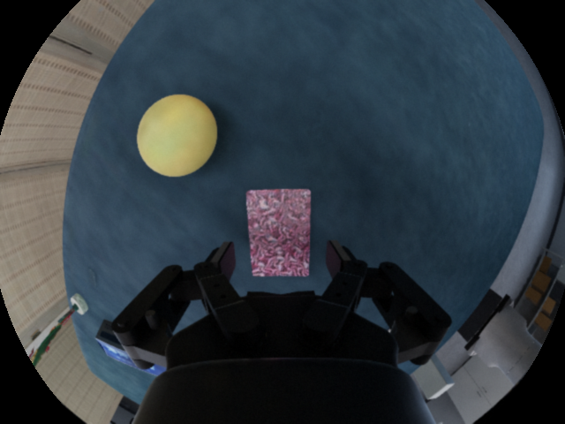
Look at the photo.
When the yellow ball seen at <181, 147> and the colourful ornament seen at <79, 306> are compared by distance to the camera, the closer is the yellow ball.
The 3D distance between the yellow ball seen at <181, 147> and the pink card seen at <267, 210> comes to 9.1 cm.
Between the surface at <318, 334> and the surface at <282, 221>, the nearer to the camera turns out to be the surface at <318, 334>.
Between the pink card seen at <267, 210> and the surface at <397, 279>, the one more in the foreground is the surface at <397, 279>.
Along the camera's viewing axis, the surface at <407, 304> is 7.1 cm out.
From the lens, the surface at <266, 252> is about 18.5 cm away.
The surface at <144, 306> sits 6.6 cm from the camera.
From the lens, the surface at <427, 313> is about 6.0 cm away.
